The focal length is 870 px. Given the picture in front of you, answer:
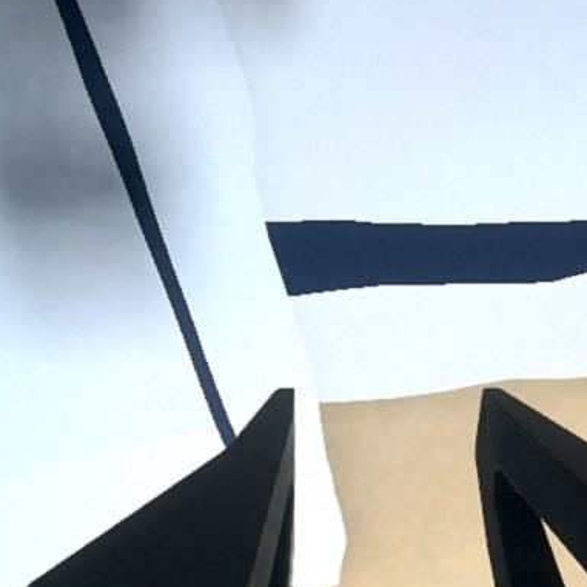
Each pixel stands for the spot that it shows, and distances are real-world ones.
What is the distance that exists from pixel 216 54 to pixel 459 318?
10.3cm

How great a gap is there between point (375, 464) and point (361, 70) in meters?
0.151

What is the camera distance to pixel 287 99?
223mm

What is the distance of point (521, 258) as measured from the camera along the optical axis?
25.0 centimetres

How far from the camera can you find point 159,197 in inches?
8.94

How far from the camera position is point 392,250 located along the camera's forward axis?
0.244 meters

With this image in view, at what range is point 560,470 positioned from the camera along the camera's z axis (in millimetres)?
104

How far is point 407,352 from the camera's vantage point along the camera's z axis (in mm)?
260

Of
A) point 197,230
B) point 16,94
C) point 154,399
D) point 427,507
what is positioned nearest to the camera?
point 16,94

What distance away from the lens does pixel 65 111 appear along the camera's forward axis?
0.215m

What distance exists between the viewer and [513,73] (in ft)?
0.745

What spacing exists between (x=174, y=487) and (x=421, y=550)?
25.2 cm

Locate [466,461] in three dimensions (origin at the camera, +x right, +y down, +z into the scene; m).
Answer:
(0.063, 0.062, 0.317)

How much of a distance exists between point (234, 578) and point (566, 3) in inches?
7.51

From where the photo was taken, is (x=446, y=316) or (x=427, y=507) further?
(x=427, y=507)

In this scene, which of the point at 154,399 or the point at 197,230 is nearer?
the point at 197,230

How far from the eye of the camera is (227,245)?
0.236m

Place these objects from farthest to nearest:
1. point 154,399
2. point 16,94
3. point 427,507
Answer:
point 427,507 → point 154,399 → point 16,94

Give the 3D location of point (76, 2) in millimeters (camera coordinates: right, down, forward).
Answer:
(-50, -67, 204)

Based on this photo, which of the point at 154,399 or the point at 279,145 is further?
the point at 154,399

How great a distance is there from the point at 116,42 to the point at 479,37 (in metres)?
0.090

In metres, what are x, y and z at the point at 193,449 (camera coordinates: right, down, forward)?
(-0.031, 0.048, 0.265)
